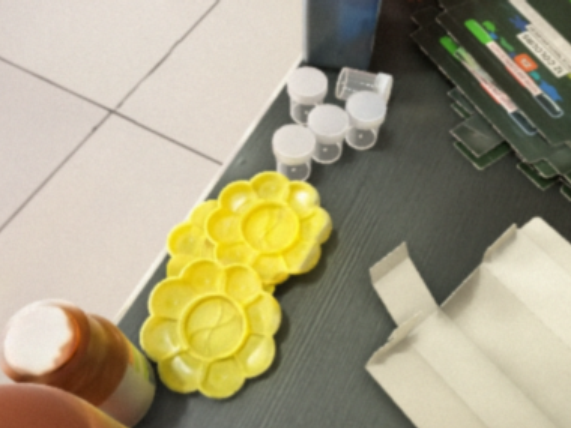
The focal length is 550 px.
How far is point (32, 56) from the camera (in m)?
0.787
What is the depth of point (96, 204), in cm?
67.7
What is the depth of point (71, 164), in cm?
70.3
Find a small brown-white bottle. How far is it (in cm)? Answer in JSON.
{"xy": [125, 371], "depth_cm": 27.2}
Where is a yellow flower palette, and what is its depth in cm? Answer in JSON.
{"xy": [211, 325], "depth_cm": 34.0}
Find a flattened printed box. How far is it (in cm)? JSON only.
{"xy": [433, 33], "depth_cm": 47.2}
